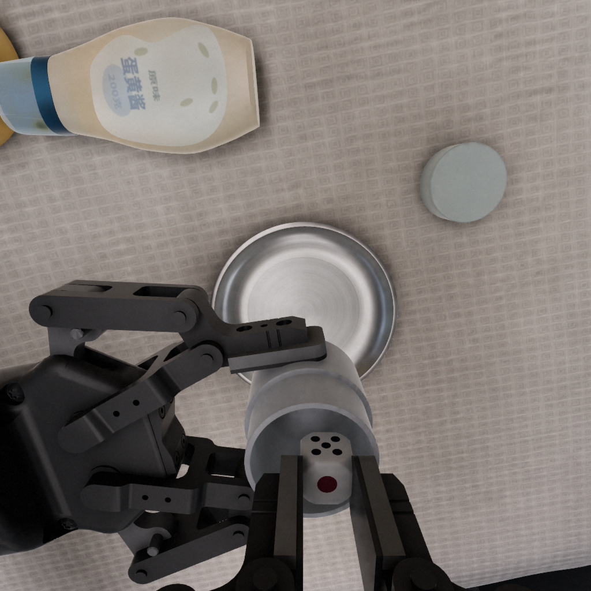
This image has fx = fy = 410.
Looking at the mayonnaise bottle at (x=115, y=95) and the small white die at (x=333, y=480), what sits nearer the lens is the small white die.
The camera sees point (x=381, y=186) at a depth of 28.9 cm.
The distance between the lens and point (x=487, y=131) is 28.1 cm.
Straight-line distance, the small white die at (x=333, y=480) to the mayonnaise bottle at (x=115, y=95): 22.8 cm.
